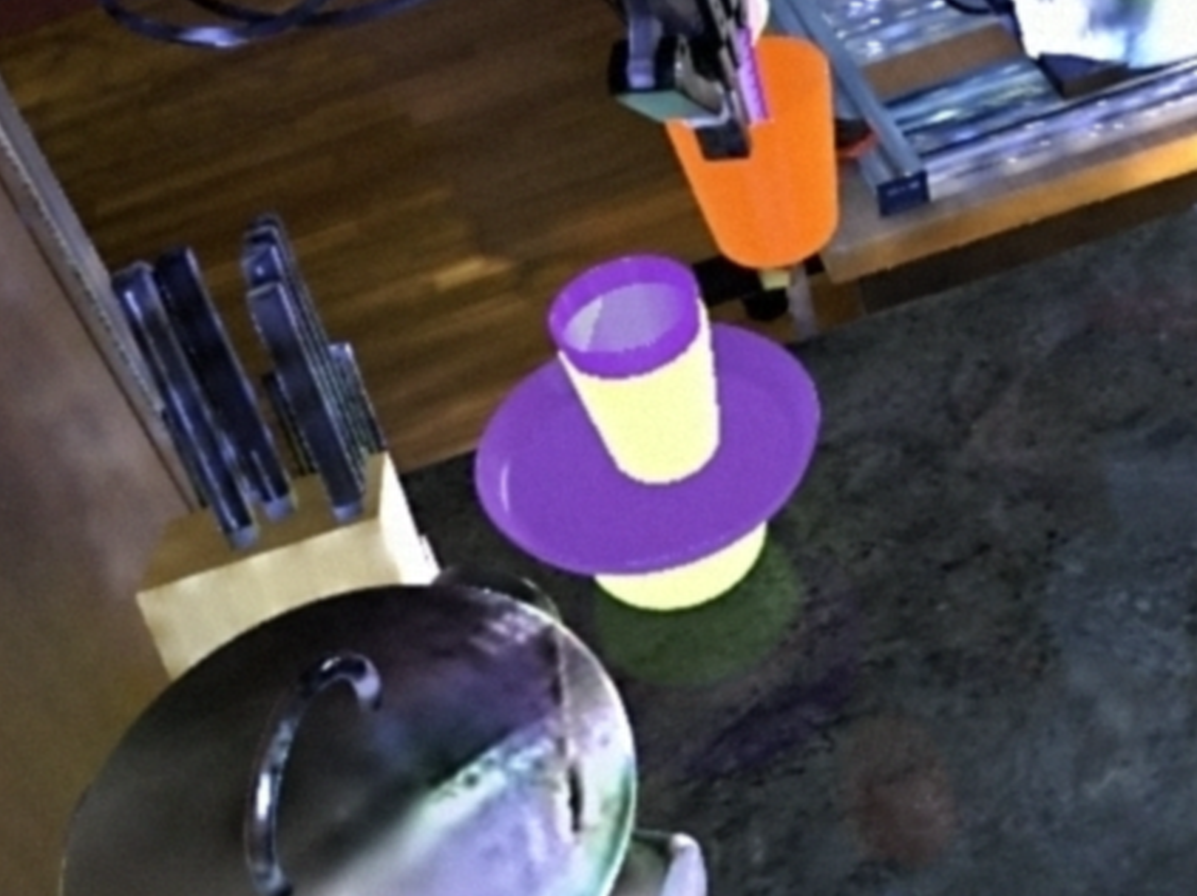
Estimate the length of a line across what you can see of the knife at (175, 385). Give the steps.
Real size ≈ 12.8 cm
Opposite edges: (125, 269), (245, 546)
Apparent size = sqrt((245 - 125)^2 + (546 - 269)^2) = 302 px
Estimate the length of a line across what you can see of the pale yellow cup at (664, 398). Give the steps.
Real size ≈ 6.5 cm
Opposite edges: (596, 424), (714, 380)
Apparent size = sqrt((714 - 596)^2 + (424 - 380)^2) = 126 px
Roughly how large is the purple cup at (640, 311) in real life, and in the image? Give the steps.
Real size ≈ 7.7 cm
Opposite edges: (561, 351), (694, 284)
Apparent size = sqrt((694 - 561)^2 + (351 - 284)^2) = 149 px
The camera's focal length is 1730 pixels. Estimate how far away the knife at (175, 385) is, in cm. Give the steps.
Distance = focal length * real size / apparent size = 1730 * 12.8 / 302 = 73.3 cm
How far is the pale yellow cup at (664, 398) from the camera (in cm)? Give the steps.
Distance = focal length * real size / apparent size = 1730 * 6.5 / 126 = 89.2 cm
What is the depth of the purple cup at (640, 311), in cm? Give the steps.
Distance = focal length * real size / apparent size = 1730 * 7.7 / 149 = 89.4 cm
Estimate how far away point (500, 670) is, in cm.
49.3
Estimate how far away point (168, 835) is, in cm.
47.7
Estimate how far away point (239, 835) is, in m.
0.468
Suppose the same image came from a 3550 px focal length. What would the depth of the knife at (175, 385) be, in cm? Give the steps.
Distance = focal length * real size / apparent size = 3550 * 12.8 / 302 = 150.5 cm
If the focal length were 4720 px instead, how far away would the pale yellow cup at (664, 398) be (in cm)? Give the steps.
Distance = focal length * real size / apparent size = 4720 * 6.5 / 126 = 243.5 cm
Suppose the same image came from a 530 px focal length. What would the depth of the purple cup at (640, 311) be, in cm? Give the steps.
Distance = focal length * real size / apparent size = 530 * 7.7 / 149 = 27.4 cm
